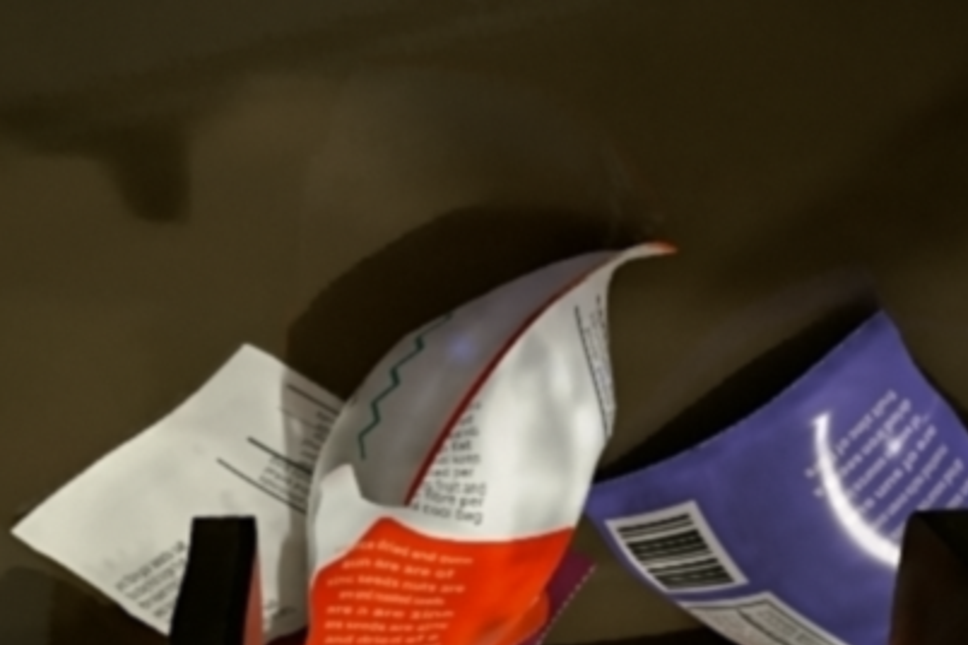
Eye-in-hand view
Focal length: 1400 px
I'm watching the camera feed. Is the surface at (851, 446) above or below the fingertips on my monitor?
above

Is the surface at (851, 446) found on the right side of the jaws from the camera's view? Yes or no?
yes

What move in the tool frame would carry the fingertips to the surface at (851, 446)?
right 6.8 cm; down 1.9 cm; forward 8.1 cm

